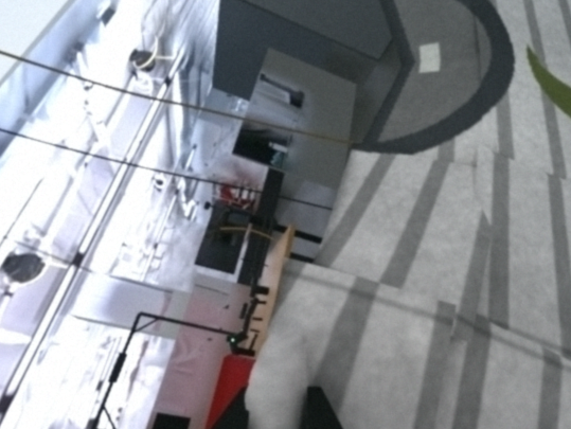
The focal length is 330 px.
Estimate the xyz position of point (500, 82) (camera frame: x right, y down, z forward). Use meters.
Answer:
(0.119, -0.073, 0.177)

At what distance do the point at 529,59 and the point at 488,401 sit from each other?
0.634 ft

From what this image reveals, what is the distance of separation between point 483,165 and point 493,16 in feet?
0.393

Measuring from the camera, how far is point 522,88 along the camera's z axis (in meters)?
0.176

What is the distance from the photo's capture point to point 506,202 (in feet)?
0.445

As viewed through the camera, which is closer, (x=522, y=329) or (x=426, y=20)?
(x=522, y=329)

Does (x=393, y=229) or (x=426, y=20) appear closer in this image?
(x=393, y=229)

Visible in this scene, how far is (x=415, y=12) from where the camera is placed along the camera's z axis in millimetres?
221

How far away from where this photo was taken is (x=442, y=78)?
19.2cm

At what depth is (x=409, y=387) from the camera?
0.298 ft

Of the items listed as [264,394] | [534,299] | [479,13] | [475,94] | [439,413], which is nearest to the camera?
[264,394]

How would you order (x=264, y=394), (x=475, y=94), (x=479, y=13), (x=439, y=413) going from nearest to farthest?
(x=264, y=394) → (x=439, y=413) → (x=475, y=94) → (x=479, y=13)

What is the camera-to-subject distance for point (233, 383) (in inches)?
71.24

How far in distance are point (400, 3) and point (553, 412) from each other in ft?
0.805

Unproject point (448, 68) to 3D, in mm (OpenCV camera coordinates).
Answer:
(99, -88, 195)

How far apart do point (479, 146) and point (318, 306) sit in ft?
0.381

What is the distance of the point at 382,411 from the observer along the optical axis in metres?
0.089

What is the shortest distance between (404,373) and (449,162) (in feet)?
0.355

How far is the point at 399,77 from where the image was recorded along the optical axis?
0.205 m

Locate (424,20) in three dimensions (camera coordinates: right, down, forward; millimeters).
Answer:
(92, -128, 217)

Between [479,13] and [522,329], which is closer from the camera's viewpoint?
[522,329]

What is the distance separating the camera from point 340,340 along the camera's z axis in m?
0.095

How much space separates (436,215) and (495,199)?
0.027 metres
